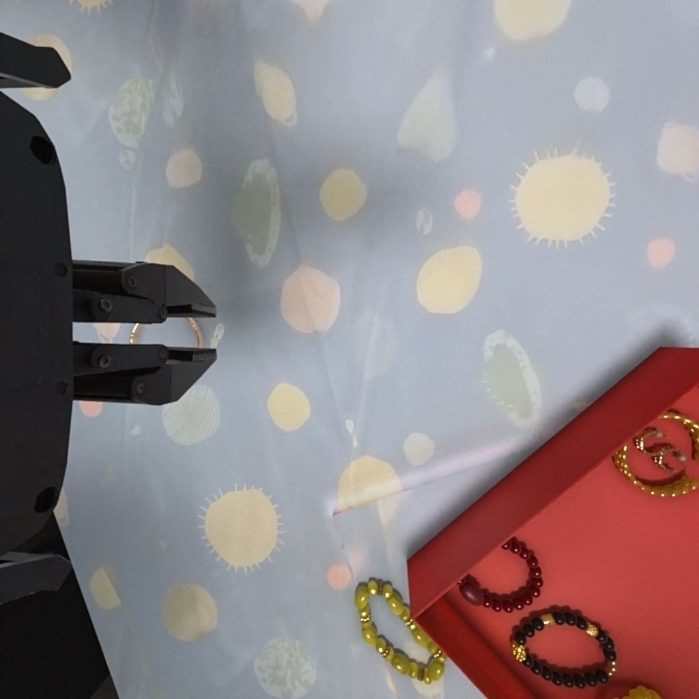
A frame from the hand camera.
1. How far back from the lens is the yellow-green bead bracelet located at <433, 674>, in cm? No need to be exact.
24
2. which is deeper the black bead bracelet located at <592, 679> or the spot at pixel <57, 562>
black bead bracelet located at <592, 679>
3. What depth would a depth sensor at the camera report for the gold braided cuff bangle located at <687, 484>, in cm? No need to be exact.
22
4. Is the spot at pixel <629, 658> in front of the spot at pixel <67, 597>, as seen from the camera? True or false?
true
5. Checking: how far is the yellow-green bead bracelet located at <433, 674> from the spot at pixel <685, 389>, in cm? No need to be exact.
26
